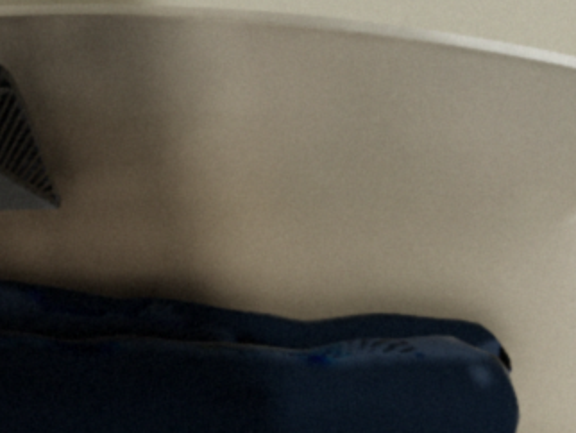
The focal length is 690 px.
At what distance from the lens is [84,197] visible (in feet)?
0.671

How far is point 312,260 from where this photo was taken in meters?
0.215

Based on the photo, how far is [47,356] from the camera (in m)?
0.188

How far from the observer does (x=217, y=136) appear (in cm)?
19.5

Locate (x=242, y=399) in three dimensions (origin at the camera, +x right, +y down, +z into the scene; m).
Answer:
(-0.013, 0.050, 0.182)

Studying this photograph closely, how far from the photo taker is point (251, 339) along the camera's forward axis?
209 mm

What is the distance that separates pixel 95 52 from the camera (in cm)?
18.3

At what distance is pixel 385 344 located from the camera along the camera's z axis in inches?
7.83

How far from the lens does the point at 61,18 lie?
178 mm

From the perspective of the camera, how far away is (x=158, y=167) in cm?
20.0
